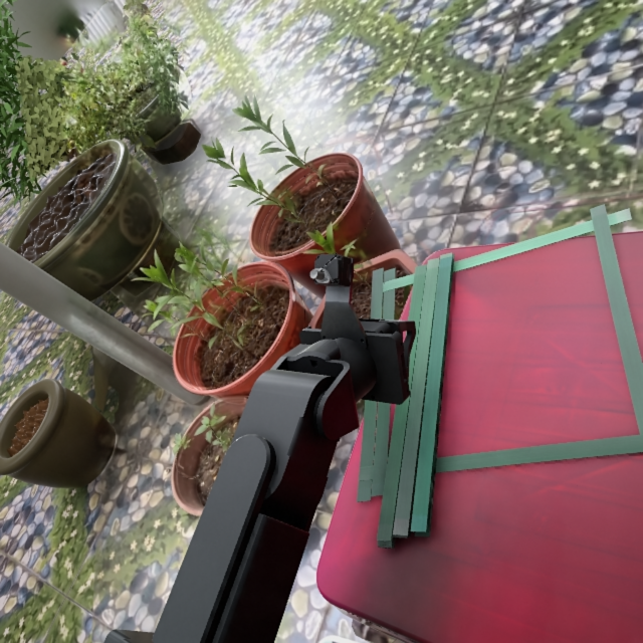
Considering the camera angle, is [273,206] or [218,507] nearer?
[218,507]

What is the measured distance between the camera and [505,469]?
528 millimetres

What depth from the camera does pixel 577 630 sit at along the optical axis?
0.43 metres

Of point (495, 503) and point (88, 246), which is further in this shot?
point (88, 246)

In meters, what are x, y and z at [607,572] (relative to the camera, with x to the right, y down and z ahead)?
(0.220, 0.193, 0.440)

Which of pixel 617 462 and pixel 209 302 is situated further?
pixel 209 302

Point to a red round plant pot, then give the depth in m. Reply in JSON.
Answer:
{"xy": [250, 315], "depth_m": 1.413}

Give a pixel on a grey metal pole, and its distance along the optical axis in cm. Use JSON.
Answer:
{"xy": [14, 270], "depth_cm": 126.8}

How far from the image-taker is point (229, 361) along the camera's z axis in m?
1.36

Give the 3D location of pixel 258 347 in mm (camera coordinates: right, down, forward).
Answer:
(-146, 60, 1326)

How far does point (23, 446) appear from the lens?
1.61 m

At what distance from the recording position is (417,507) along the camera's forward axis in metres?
0.54

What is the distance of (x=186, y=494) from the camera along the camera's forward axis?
125.3 centimetres

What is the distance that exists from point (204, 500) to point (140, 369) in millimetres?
441

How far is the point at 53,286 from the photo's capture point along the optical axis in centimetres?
133.6

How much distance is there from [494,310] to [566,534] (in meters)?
0.25

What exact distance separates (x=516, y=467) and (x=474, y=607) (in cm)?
12.5

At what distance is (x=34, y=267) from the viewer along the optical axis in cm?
131.3

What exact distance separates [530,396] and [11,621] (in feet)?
5.52

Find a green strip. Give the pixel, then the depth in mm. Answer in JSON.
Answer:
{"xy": [435, 373], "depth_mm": 614}
